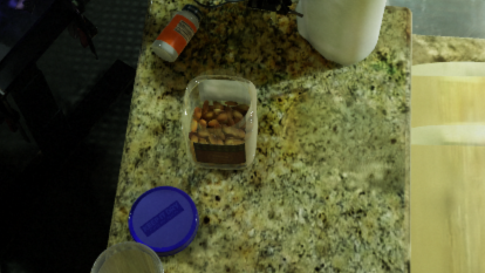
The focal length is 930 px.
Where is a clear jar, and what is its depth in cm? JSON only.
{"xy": [218, 94], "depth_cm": 161.9}
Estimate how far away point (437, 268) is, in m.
1.649
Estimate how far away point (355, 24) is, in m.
1.604
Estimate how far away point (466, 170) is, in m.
1.744
